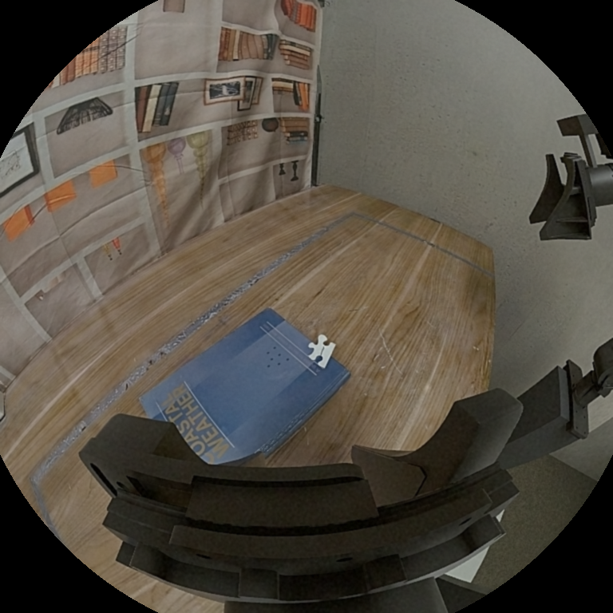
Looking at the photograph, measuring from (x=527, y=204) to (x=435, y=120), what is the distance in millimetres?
414

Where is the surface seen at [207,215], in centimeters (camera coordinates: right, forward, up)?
(-27.2, 57.5, 25.0)

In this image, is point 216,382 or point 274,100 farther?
point 274,100

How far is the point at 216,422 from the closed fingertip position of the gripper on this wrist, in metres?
0.154

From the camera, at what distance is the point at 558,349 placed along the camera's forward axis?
0.572 meters

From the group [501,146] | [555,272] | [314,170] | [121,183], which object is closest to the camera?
[121,183]

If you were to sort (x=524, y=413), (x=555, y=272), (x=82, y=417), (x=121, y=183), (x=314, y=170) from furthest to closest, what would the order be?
(x=314, y=170) > (x=555, y=272) > (x=524, y=413) > (x=121, y=183) > (x=82, y=417)

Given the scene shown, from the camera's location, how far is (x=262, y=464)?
123 millimetres

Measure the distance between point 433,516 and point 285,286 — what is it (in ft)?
1.413

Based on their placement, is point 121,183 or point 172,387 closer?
point 172,387

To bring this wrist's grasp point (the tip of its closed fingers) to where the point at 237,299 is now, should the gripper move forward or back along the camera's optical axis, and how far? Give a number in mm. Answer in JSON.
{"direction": "forward", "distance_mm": 278}

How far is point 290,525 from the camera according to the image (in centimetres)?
2.3

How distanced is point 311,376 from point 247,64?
0.747 m

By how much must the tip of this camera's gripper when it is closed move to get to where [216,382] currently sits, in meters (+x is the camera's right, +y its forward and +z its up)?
(-0.116, 0.141, 0.000)

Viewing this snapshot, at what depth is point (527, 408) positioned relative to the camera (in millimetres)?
355

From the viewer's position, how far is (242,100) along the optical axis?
42.7 centimetres

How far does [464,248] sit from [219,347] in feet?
2.383

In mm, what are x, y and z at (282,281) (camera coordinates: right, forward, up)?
(-47, 451, 49)

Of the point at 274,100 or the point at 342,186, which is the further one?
the point at 342,186

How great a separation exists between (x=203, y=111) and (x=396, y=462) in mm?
667

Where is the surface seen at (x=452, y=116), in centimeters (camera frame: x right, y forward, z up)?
(47.0, 47.5, 61.2)

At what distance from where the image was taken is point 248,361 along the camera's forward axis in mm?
301

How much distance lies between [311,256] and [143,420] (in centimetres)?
49.5

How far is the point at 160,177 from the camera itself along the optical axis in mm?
393

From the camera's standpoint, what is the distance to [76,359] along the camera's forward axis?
286 millimetres

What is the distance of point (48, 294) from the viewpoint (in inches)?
10.52

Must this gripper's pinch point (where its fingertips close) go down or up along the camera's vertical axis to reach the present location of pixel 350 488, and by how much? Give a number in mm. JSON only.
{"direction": "up", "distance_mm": 69}
